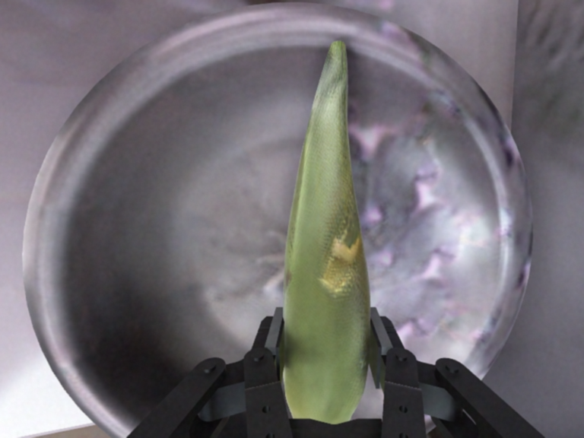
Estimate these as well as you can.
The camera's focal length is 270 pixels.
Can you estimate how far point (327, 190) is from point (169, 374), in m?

0.154 metres.

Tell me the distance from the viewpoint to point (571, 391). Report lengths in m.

0.172 metres.

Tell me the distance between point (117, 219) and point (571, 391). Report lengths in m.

0.318 metres.

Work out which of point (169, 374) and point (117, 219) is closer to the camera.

Point (117, 219).

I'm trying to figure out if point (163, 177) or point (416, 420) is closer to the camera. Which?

Point (416, 420).

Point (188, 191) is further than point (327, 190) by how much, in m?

0.048 metres.

